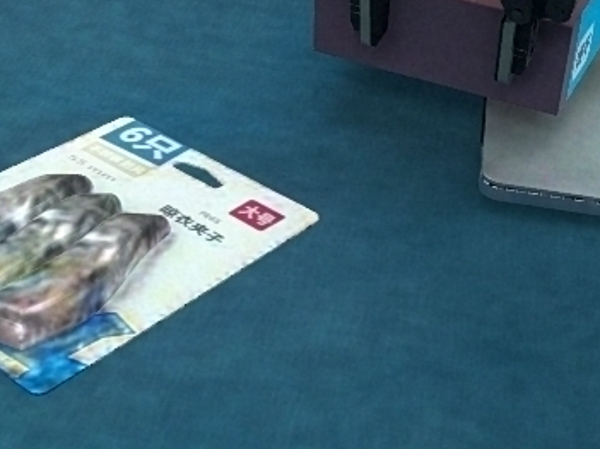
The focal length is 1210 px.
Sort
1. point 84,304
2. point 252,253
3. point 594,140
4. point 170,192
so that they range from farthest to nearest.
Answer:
point 594,140 → point 170,192 → point 252,253 → point 84,304

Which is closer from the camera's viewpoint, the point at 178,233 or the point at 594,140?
the point at 178,233

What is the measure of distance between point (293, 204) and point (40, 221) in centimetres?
11.6

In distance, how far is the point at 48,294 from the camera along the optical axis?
0.480 meters

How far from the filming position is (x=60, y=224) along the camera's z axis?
51.8cm

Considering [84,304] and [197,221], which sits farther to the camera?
[197,221]

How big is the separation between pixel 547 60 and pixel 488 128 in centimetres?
5.1

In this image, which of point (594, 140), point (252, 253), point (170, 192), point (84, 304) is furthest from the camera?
point (594, 140)

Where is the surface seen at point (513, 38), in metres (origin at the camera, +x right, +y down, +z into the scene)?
(0.098, -0.085, 0.552)

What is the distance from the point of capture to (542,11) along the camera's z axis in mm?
538

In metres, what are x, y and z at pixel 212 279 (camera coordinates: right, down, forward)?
(-0.037, 0.023, 0.515)

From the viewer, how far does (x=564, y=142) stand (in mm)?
602

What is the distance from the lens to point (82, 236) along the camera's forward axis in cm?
51.9

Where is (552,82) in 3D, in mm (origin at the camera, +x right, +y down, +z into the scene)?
(122, -69, 581)

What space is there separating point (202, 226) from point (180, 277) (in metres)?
0.039

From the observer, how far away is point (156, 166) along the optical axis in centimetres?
58.4

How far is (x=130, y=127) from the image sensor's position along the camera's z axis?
0.611 m

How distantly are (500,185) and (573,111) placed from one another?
8.6 cm

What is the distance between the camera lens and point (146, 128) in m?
0.611

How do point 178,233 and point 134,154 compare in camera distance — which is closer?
point 178,233

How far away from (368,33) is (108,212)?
15.5 cm

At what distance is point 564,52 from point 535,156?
0.053 metres

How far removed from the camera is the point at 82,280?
489 millimetres
